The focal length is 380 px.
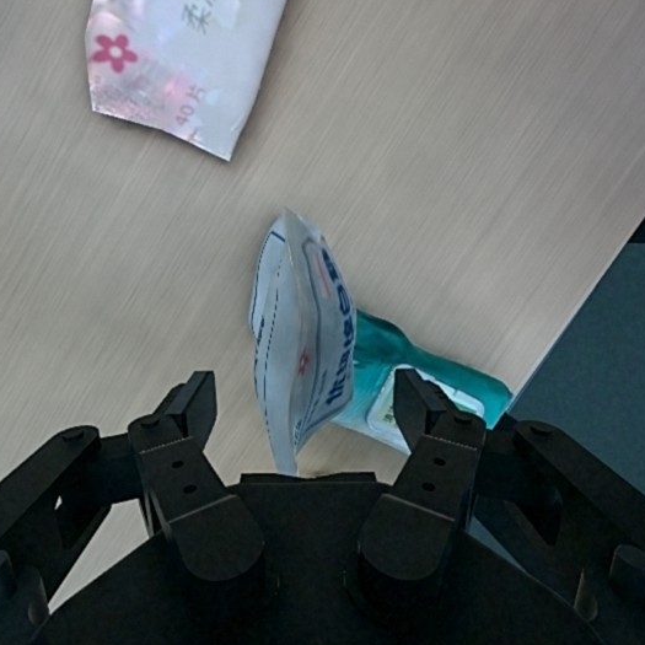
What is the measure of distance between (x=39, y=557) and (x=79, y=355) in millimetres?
244

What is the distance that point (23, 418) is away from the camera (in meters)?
0.28

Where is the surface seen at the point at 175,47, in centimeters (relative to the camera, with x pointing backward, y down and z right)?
(-22.0, -16.5, -9.0)

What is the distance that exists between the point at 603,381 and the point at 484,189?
5.157 feet

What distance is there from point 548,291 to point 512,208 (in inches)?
3.98

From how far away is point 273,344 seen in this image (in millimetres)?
169

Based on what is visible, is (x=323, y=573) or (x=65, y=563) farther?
(x=65, y=563)

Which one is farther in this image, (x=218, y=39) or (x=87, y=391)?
(x=87, y=391)

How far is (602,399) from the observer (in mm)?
1581

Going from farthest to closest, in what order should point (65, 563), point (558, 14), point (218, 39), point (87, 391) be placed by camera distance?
1. point (558, 14)
2. point (87, 391)
3. point (218, 39)
4. point (65, 563)

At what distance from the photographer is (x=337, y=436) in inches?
14.58

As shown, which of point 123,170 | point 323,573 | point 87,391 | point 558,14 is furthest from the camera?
point 558,14

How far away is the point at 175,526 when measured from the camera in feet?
0.19

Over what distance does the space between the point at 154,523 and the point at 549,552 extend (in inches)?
3.60

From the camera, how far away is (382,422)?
314 millimetres

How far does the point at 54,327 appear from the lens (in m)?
0.27

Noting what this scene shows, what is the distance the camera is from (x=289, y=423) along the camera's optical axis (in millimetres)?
150

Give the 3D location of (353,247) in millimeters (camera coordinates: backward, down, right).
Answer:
(-327, -64, 24)

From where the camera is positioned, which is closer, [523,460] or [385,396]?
[523,460]

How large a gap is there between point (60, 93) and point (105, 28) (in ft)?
0.18

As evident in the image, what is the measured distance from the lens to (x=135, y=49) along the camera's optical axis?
215mm

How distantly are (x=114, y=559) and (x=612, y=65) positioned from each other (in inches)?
25.16

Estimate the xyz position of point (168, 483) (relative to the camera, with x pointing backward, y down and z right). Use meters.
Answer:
(-0.072, 0.032, -0.031)
